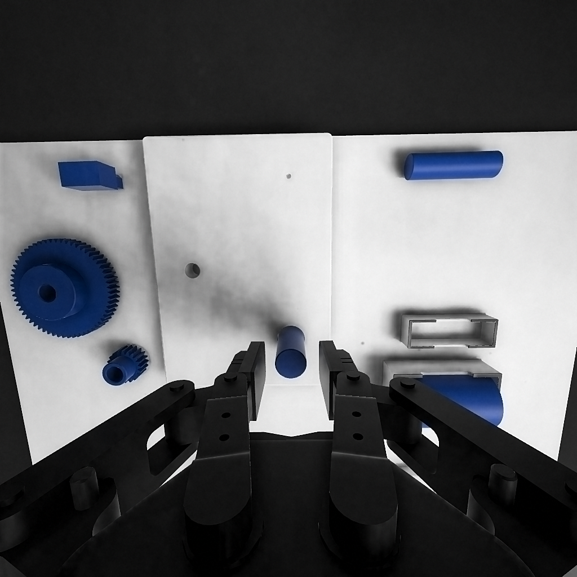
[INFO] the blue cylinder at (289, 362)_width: 15 millimeters.
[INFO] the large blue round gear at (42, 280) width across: 63 millimeters.
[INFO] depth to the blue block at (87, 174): 154 millimeters.
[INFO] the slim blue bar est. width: 14 millimeters.
